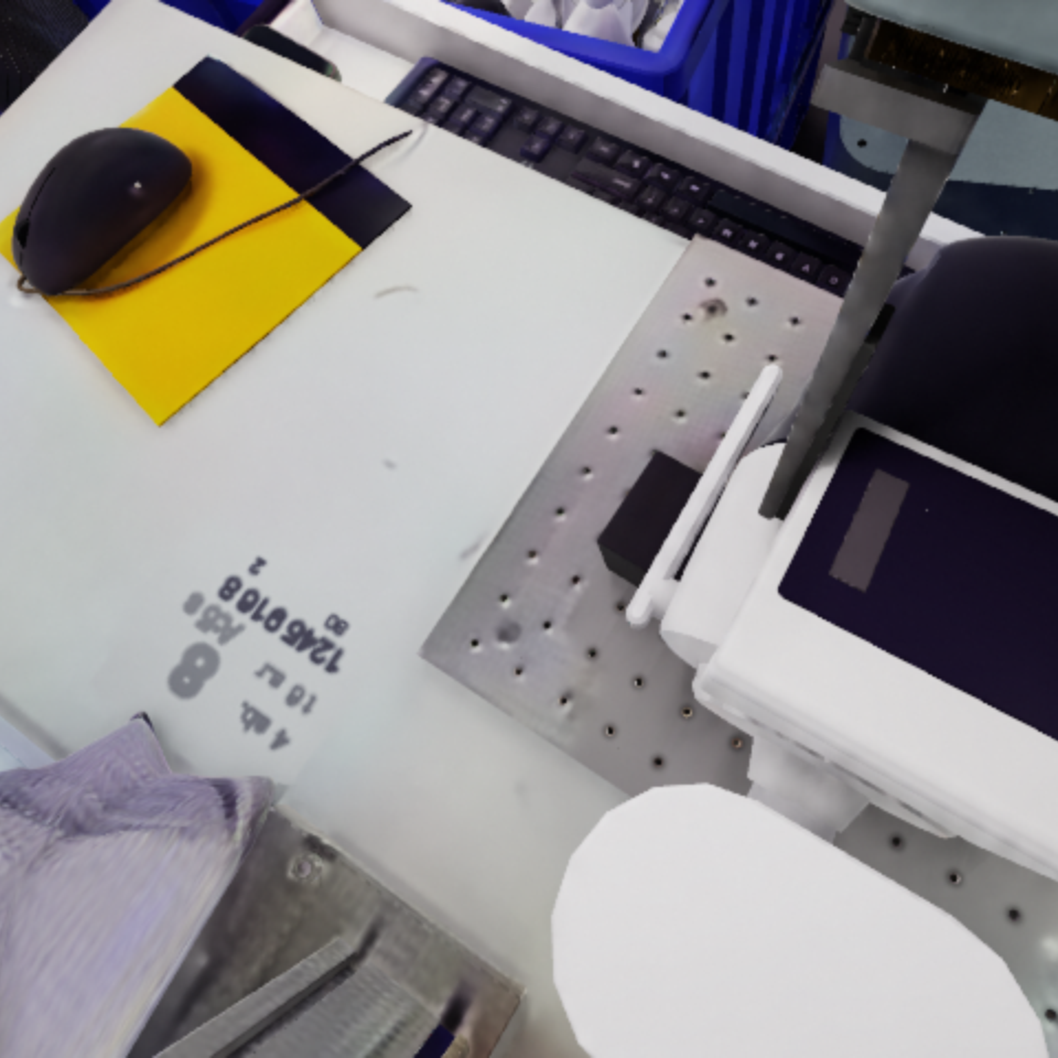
> What's the physical length of the black mouse at [82, 197]? Tell me briefly.
The span of the black mouse at [82, 197] along its longest direction is 11.0 cm.
